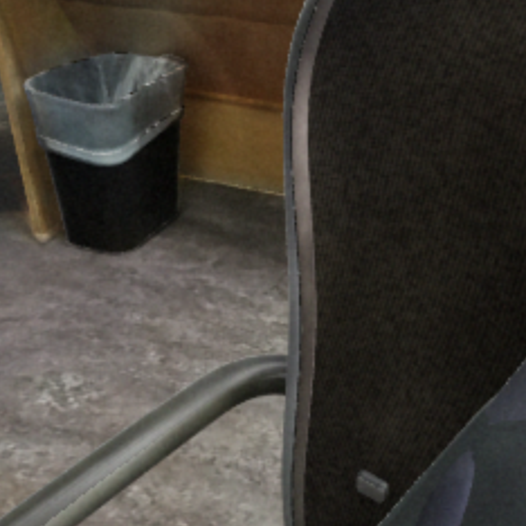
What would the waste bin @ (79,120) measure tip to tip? 0.49 m
